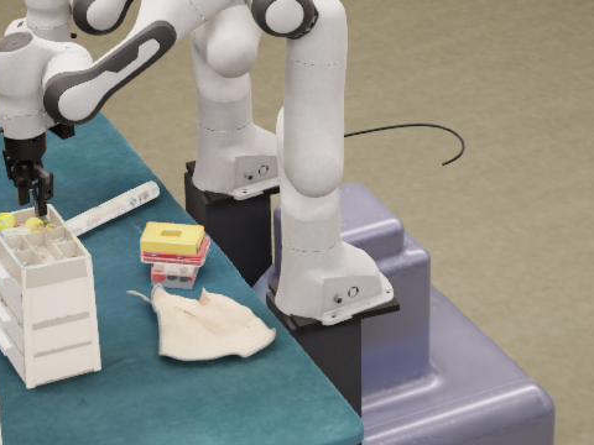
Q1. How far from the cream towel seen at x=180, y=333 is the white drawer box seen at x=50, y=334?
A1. Around 0.27 meters.

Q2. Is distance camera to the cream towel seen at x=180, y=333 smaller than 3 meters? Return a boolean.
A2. false

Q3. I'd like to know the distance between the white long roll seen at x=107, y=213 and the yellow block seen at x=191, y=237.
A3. Close to 0.27 meters.

